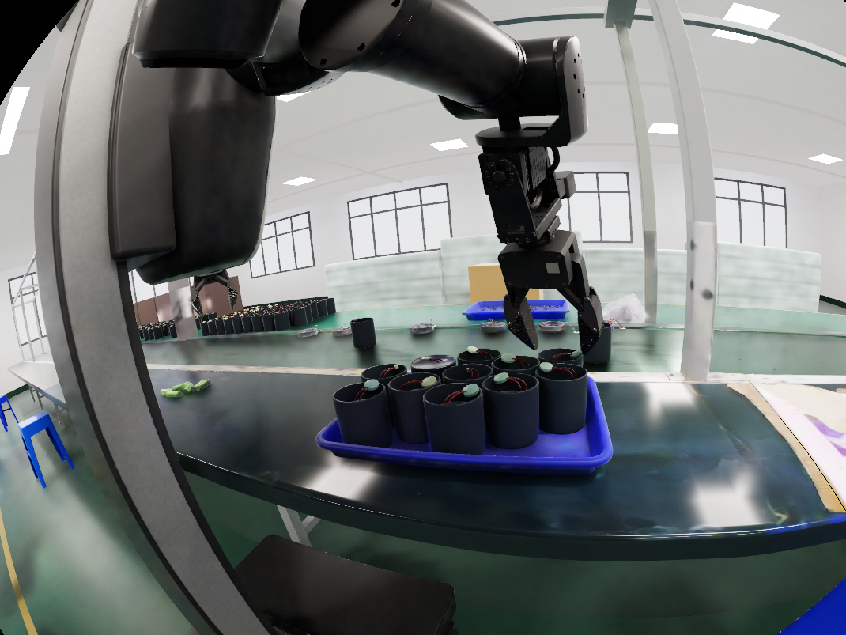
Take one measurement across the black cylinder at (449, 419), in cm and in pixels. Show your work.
Real size ~ 6.0 cm
Edge pixels: (426, 421), (483, 418)
Size in the image = sqrt((483 - 426)**2 + (421 - 418)**2) = 57 px
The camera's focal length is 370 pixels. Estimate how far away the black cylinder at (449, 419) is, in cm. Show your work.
Distance from the camera = focal length * real size / size in the image = 370 * 6.0 / 57 = 38.9 cm
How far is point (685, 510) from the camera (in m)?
0.263
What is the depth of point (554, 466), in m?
0.321
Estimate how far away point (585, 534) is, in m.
0.263
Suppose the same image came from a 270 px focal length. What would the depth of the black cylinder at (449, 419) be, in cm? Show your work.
Distance from the camera = focal length * real size / size in the image = 270 * 6.0 / 57 = 28.4 cm
